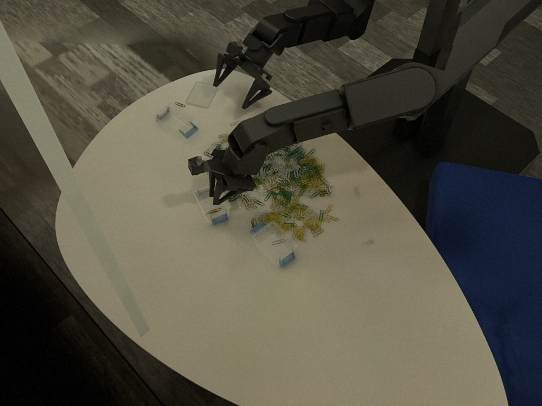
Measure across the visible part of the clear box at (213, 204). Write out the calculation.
Actual span: about 9.3 cm
Endpoints: (204, 185), (223, 222)
Span in pixels = sqrt((223 - 204)^2 + (222 - 185)^2) = 42 px
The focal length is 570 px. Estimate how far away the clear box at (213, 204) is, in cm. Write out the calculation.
Depth = focal length * actual span / span in pixels = 570 * 9.3 / 42 = 126.2 cm
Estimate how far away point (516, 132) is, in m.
1.857
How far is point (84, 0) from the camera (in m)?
2.623
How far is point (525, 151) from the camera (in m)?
1.810
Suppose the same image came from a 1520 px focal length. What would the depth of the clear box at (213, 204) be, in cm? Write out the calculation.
Depth = focal length * actual span / span in pixels = 1520 * 9.3 / 42 = 336.6 cm
